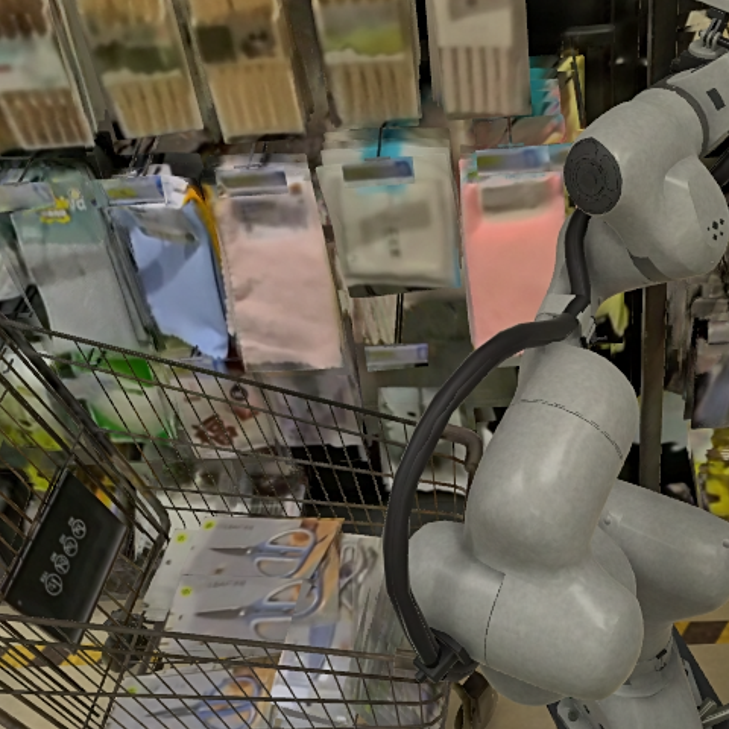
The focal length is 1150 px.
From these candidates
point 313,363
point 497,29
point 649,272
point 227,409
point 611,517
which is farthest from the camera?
point 227,409

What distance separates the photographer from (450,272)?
1.75 metres

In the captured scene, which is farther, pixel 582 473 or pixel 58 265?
pixel 58 265

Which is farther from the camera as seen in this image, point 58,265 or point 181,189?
point 58,265

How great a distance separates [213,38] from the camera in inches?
60.14

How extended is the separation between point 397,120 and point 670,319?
783 mm

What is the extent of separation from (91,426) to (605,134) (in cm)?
102.8

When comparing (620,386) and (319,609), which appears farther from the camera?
(319,609)

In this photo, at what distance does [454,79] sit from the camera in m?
1.54

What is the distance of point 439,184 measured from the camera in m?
1.64

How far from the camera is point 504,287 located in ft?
5.59

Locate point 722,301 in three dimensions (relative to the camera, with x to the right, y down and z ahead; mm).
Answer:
(577, -101, 1835)

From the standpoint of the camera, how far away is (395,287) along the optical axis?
5.845 ft

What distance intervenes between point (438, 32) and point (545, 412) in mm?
720

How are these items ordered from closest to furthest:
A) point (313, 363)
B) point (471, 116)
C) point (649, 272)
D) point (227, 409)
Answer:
point (649, 272) → point (471, 116) → point (313, 363) → point (227, 409)

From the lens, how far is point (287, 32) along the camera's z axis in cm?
153.8

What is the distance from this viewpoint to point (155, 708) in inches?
65.05

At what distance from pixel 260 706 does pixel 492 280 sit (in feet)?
2.25

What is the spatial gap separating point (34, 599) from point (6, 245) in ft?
1.84

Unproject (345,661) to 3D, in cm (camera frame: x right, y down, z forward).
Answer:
(-2.5, 39.9, 157.0)

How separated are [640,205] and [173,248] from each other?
0.91 meters

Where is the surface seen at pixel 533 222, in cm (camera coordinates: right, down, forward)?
(24.3, -20.4, 164.3)

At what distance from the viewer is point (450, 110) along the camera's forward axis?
157.6cm
